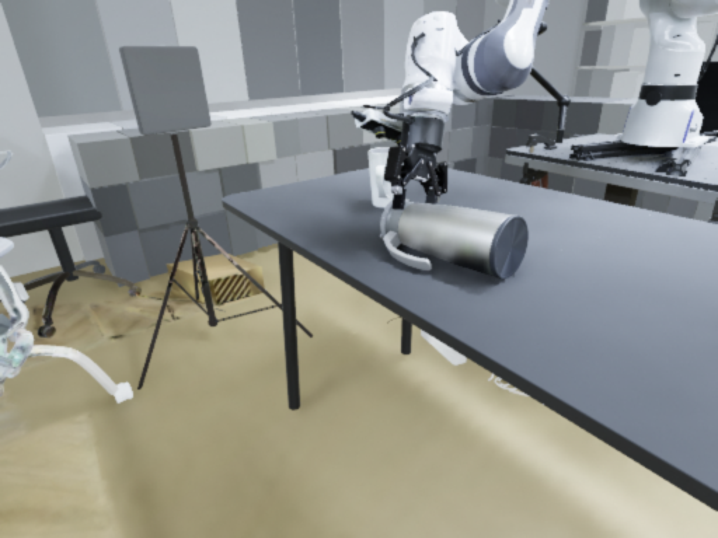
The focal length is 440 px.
For the spot at pixel (330, 252) versus the tall lidded container located at (457, 245), closer to the camera is the tall lidded container located at (457, 245).
The image puts the spot at pixel (680, 51) at a depth of 100.1 cm.
In this image, the depth of the spot at pixel (436, 104) is roughly 71.4 cm.
In this photo, of the spot at pixel (662, 470) and the spot at pixel (676, 30), the more distant one is the spot at pixel (676, 30).
The distance from the camera to the spot at pixel (279, 191) comes out to 121.4 cm.
Relative to the camera, the spot at pixel (596, 175) sits at a depth of 111.3 cm.
A straight line from the spot at pixel (680, 51) to the tall lidded container located at (457, 245) would be 80.4 cm long.
The distance of the spot at pixel (676, 30) from the spot at pixel (330, 252) is about 97.3 cm.
